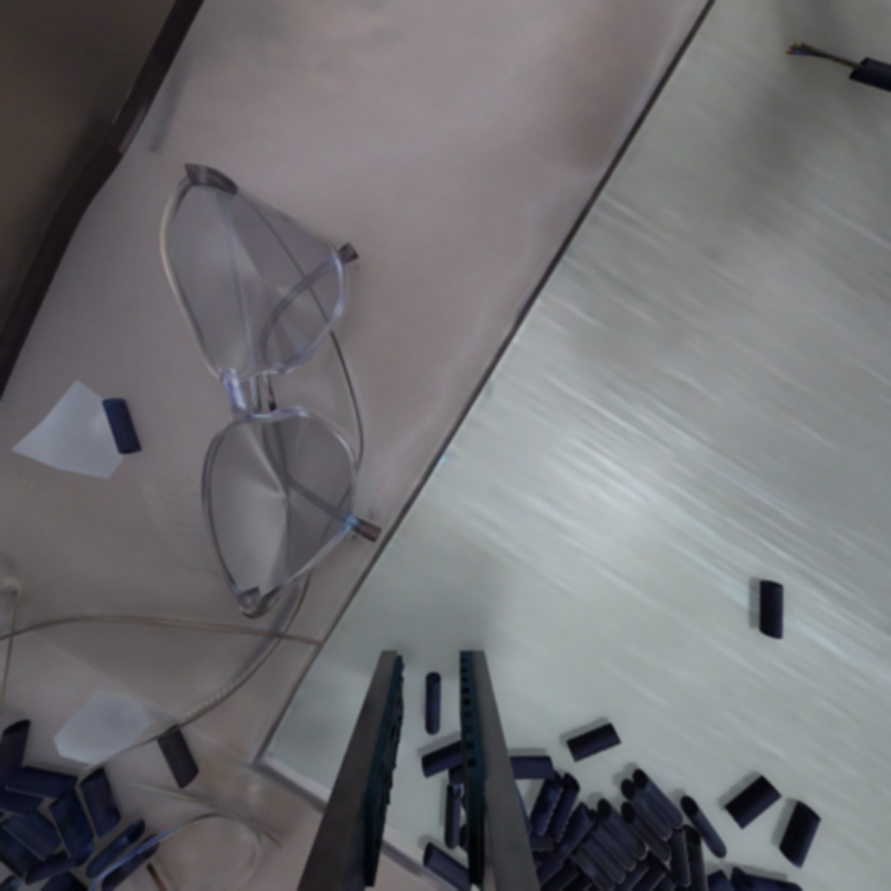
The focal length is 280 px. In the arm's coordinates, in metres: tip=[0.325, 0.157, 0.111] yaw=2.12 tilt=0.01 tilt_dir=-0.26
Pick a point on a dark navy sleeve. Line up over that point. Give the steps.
Dark navy sleeve: pixel (435, 720)
Spot straight below the gripper: (434, 655)
Gap right in the image ≈ 0.000 m
Gap up in the image ≈ -0.021 m
Image right, in the arm's axes = (cos(yaw), sin(yaw)) = (cos(2.12), sin(2.12)) = (-0.522, 0.853)
Image up, in the arm's axes = (-sin(yaw), cos(yaw)) = (-0.853, -0.522)
Move = gap right × image right + gap up × image up = 0.000 × (-0.522, 0.853) + (-0.021) × (-0.853, -0.522) = (0.018, 0.011) m
Target = tip + move = (0.325, 0.157) + (0.018, 0.011) = (0.343, 0.168) m
Distance to move = √(0.018² + 0.011²) = 0.021 m
Lined up before moving (within 0.02 m)? 0.021 ≥ 0.02, so no
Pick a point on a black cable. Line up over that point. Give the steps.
Black cable: pixel (865, 70)
Spot straight below the gripper: (434, 655)
Gap right in the image ≈ 0.169 m
Gap up in the image ≈ 0.236 m
Image right, in the arm's axes = (cos(yaw), sin(yaw)) = (cos(2.12), sin(2.12)) = (-0.522, 0.853)
Image up, in the arm's axes = (-sin(yaw), cos(yaw)) = (-0.853, -0.522)
Move = gap right × image right + gap up × image up = 0.169 × (-0.522, 0.853) + 0.236 × (-0.853, -0.522) = (-0.290, 0.021) m
Target = tip + move = (0.325, 0.157) + (-0.290, 0.021) = (0.035, 0.178) m
Distance to move = √((-0.290)² + 0.021²) = 0.291 m
Lined up before moving (within 0.02 m)? 0.291 ≥ 0.02, so no
